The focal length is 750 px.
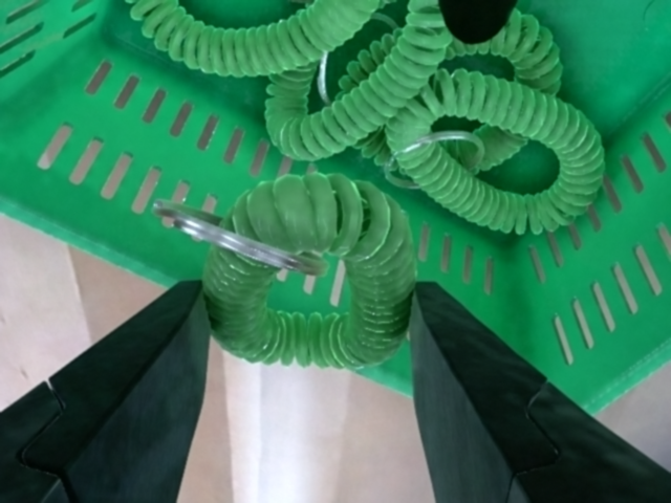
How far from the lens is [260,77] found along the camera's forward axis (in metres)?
0.188

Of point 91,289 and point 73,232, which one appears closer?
point 73,232

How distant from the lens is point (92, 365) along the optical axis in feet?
0.294

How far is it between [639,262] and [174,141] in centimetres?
11.2

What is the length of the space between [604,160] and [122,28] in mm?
125

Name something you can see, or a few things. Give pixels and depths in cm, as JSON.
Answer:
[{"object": "green ring", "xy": [346, 206], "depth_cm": 9.4}]

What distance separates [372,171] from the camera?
0.666 ft

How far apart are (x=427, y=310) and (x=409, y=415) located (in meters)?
0.181

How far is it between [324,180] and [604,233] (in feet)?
0.366

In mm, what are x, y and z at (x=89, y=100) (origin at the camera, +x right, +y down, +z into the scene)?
(-57, -35, 173)

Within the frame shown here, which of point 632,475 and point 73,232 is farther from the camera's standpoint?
point 73,232

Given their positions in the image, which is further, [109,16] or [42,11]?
[109,16]

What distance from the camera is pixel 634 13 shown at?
16.7cm

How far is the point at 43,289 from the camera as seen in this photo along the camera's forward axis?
0.255 m

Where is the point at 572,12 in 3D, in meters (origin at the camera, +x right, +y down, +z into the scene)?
(0.054, -0.054, 0.169)

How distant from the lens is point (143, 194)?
223mm

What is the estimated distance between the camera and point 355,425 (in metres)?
0.287

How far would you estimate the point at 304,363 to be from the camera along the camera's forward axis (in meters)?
0.141
